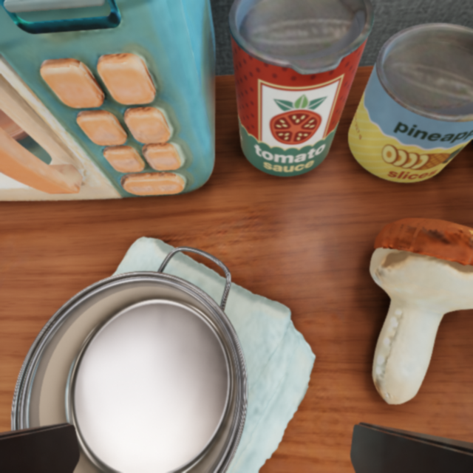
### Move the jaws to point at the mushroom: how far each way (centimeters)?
8.8cm to the right and 1.9cm up

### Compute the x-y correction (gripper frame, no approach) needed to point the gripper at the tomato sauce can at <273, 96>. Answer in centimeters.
2.3cm to the right and 10.0cm up

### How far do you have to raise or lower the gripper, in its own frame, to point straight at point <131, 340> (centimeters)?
2.1cm down

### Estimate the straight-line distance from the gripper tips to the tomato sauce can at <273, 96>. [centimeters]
13.4cm

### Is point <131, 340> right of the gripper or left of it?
left

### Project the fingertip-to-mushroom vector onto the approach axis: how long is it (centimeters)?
5.5cm

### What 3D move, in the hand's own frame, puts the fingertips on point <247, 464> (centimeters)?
1.1cm to the right, 6.7cm down and 4.5cm forward

